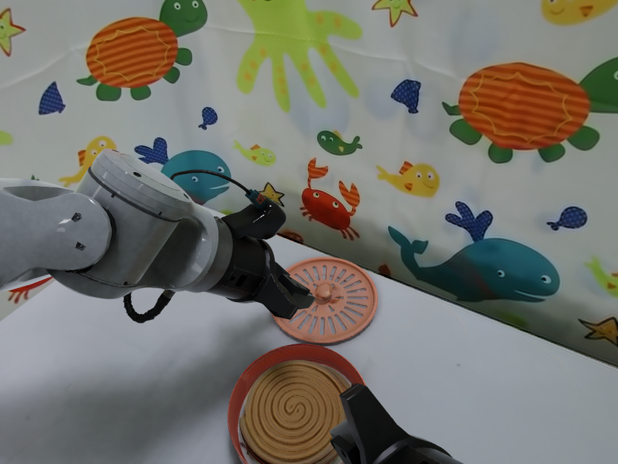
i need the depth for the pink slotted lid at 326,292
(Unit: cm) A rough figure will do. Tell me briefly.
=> Close to 61 centimetres.
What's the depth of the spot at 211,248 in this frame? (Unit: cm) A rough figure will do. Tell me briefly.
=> Around 36 centimetres.
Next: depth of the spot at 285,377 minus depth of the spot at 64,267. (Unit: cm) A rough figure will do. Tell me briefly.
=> 21 centimetres farther.
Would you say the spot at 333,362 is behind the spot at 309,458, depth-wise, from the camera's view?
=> yes
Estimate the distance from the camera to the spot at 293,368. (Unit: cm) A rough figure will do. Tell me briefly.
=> Close to 50 centimetres.
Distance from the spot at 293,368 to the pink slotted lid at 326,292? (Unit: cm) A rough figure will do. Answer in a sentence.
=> I get 14 centimetres.
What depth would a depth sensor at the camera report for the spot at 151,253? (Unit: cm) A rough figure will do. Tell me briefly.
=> About 32 centimetres.
